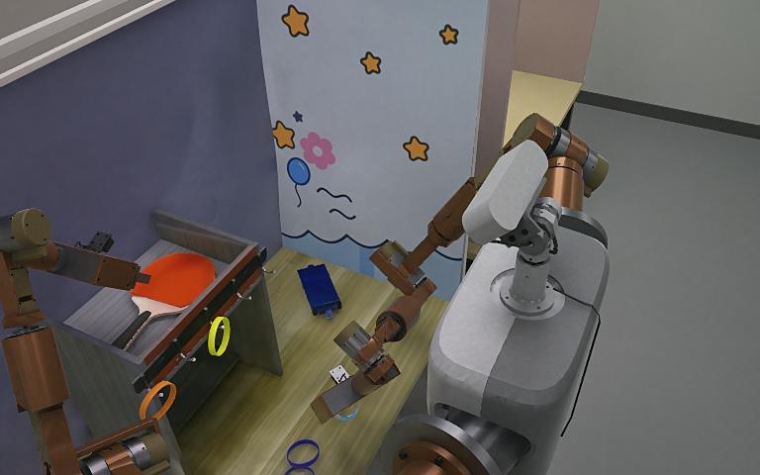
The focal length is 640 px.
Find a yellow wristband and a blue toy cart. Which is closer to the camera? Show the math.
Yellow wristband: pixel (211, 340), depth ≈ 111.8 cm
Blue toy cart: pixel (321, 278), depth ≈ 164.6 cm
Depths: 111.8 < 164.6
Closer: yellow wristband
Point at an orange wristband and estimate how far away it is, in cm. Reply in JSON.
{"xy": [161, 385], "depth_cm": 103.0}
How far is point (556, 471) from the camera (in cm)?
206.5
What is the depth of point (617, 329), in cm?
252.1
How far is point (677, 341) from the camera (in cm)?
246.5
